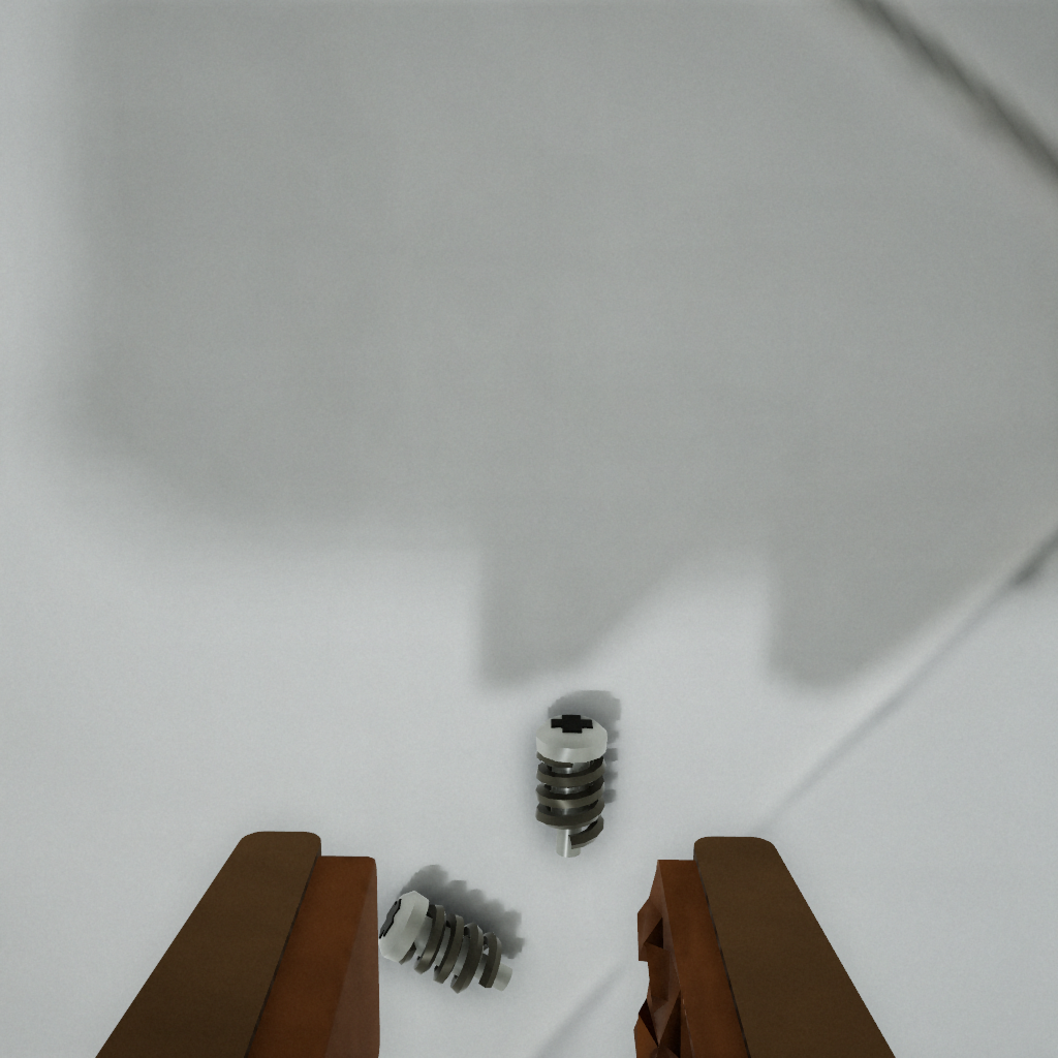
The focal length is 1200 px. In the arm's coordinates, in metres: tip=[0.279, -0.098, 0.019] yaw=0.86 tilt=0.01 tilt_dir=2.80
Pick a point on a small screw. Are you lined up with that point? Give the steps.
Small screw: at (450, 953)
Where the gripper would land: (516, 736)
Offset right in the image ≈ -0.005 m
Offset up in the image ≈ -0.016 m
Image right, in the arm's axes = (cos(yaw), sin(yaw)) = (cos(0.86), sin(0.86)) = (0.652, 0.758)
Image up, in the arm's axes = (-sin(yaw), cos(yaw)) = (-0.758, 0.652)
Move = offset right · image right + offset up · image up = -0.005 · (0.652, 0.758) + (-0.016) · (-0.758, 0.652) = (0.009, -0.014) m
Goal = tip + move = (0.279, -0.098) + (0.009, -0.014) = (0.288, -0.112) m
Distance to move = √(0.009² + (-0.014)²) = 0.017 m
Lined up (within 0.02 m)? 0.017 < 0.02, so yes
